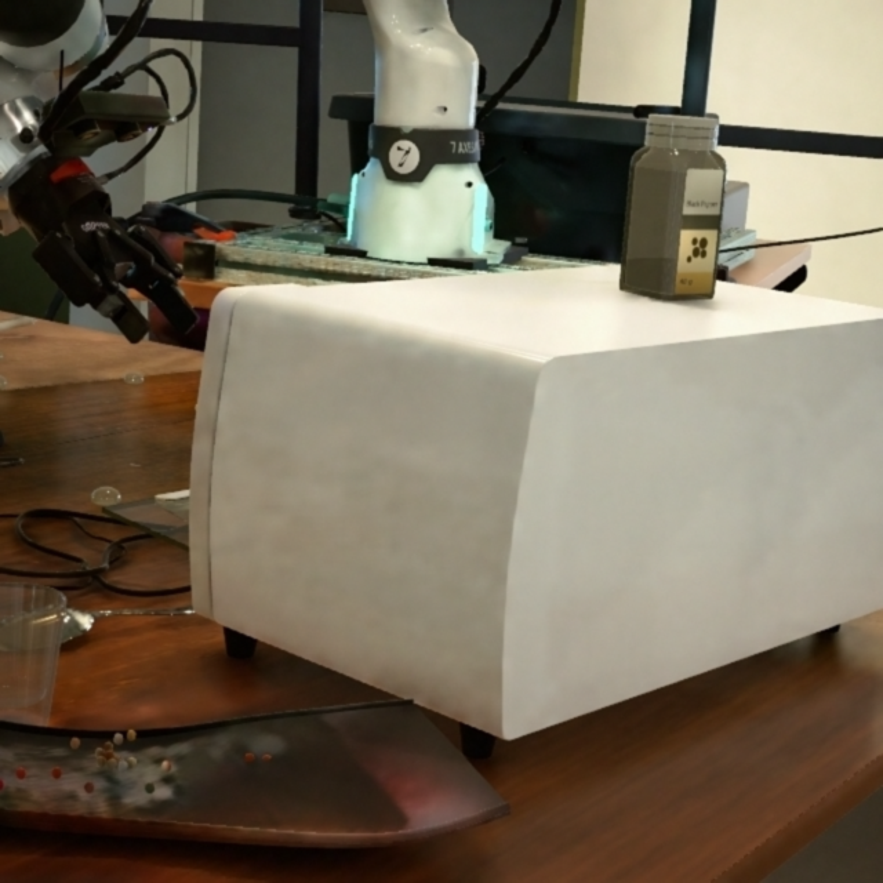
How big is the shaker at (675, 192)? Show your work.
Physical span ≈ 10.0 cm
Endpoints: (666, 300), (682, 122)
Span in pixels = √((682 - 666)² + (300 - 122)²) = 179 px
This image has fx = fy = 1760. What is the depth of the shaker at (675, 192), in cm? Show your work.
Distance = focal length · physical span / span in pixels = 1760 · 10.0 / 179 = 98.3 cm
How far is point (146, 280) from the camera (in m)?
1.465
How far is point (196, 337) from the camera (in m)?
1.945
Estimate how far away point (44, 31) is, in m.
1.379
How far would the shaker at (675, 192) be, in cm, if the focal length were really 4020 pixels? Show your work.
Distance = focal length · physical span / span in pixels = 4020 · 10.0 / 179 = 224.6 cm
